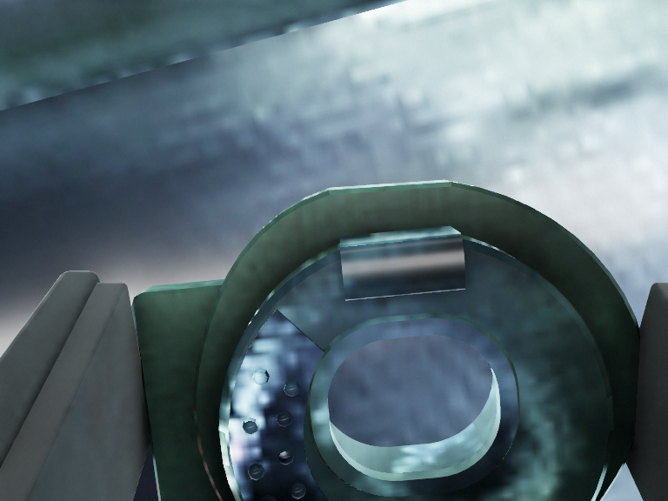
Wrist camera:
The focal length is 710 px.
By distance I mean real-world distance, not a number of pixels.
<question>Distance between the spot at pixel [525, 143] and the spot at pixel [153, 96] please
Roughly is fine. Answer in a sentence.</question>
<answer>The distance of the spot at pixel [525, 143] from the spot at pixel [153, 96] is about 7 centimetres.</answer>
<question>Depth to the spot at pixel [153, 96], please. Roughly is fine. Answer in a sentence.</question>
<answer>Measured from the camera, the spot at pixel [153, 96] is 12 centimetres away.</answer>
<question>Determine whether the spot at pixel [250, 422] is located at a distance greater than 4 centimetres from the camera. Reply YES or NO.</question>
<answer>YES</answer>
<question>I'm wondering how far the spot at pixel [233, 271] is from the spot at pixel [540, 323]. Roughly is fine. Answer in a sentence.</question>
<answer>The estimated distance from the spot at pixel [233, 271] to the spot at pixel [540, 323] is 3 centimetres.</answer>
